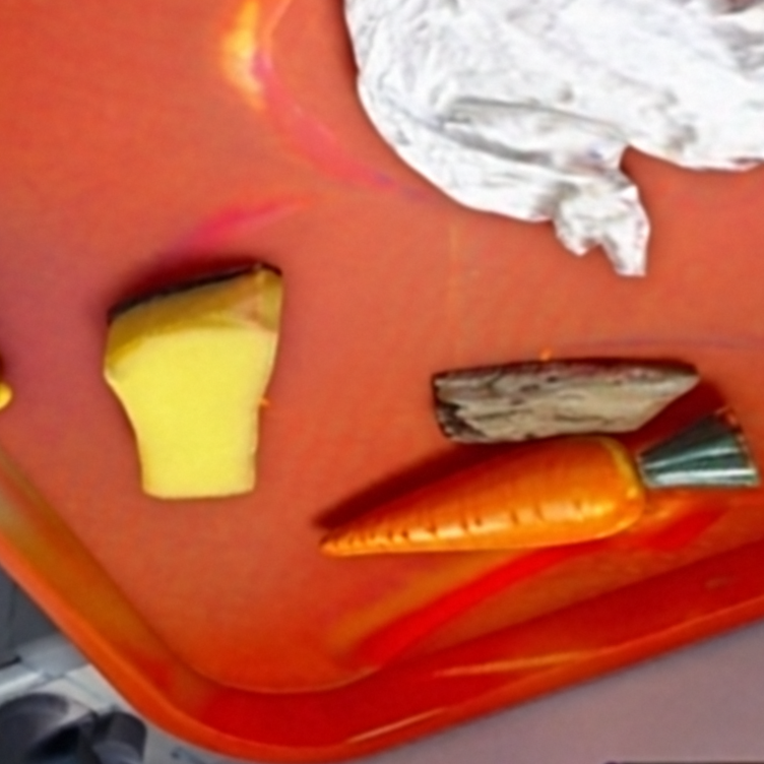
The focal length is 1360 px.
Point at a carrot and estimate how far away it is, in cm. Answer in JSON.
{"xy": [572, 494], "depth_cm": 36.5}
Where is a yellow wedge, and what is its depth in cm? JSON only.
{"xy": [225, 353], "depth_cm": 34.3}
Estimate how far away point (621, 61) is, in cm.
29.7
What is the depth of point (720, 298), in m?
0.36
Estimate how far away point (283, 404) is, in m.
0.38
